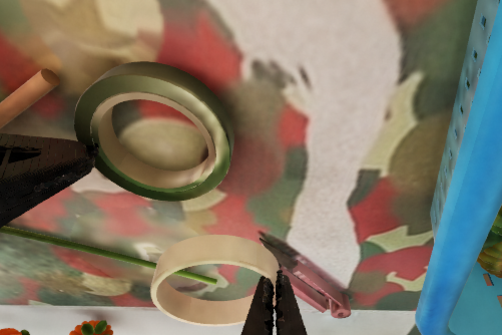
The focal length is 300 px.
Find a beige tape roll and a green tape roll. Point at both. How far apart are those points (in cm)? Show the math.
Beige tape roll: pixel (221, 248), depth ≈ 10.2 cm
Green tape roll: pixel (141, 78), depth ≈ 10.4 cm
Difference in the image plane ≈ 6.5 cm
Depth difference = 10.4 − 10.2 = 0.2 cm
Distance = √(difference in the image plane² + depth difference²) = √(6.5² + 0.2²) = 6.5 cm
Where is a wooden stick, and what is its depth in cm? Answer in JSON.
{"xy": [5, 113], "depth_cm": 11.9}
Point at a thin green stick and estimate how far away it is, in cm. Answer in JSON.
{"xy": [4, 229], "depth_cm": 17.3}
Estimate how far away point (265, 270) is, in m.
0.105
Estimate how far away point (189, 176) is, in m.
0.141
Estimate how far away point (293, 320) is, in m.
0.092
